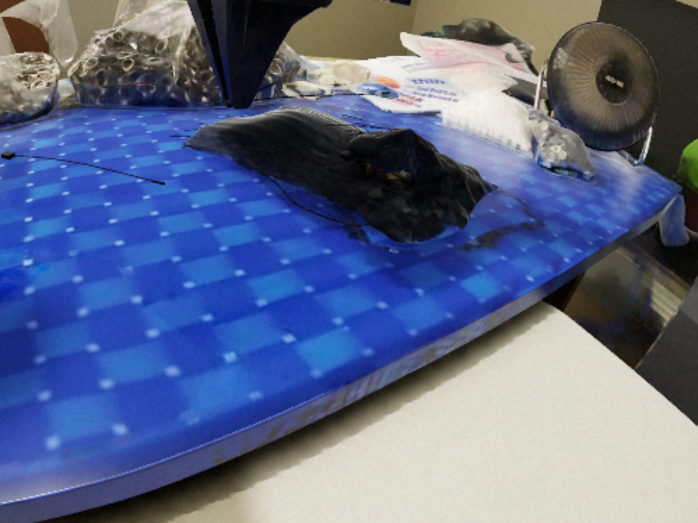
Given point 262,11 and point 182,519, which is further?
point 262,11

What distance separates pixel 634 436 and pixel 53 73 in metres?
0.53

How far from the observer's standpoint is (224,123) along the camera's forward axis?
32.5 centimetres

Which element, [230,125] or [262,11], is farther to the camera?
[230,125]

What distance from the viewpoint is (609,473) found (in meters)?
0.16

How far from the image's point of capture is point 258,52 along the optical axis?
0.20 meters

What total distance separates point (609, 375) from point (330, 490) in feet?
0.57

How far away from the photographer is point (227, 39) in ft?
0.61

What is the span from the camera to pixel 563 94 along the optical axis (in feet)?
1.70

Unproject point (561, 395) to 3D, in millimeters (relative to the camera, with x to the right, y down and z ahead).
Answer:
(110, 70, 195)

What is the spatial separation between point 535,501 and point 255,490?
110mm

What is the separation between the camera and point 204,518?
12.0cm

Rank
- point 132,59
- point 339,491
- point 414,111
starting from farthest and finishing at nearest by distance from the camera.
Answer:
point 414,111 → point 132,59 → point 339,491

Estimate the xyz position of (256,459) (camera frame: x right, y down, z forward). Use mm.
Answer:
(-33, 73, 144)

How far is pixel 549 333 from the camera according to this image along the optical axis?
0.770 feet

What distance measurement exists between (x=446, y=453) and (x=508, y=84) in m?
0.54

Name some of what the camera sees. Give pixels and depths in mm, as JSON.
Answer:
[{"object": "black desk fan", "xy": [606, 102], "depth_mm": 494}]

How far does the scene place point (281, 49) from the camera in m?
0.44
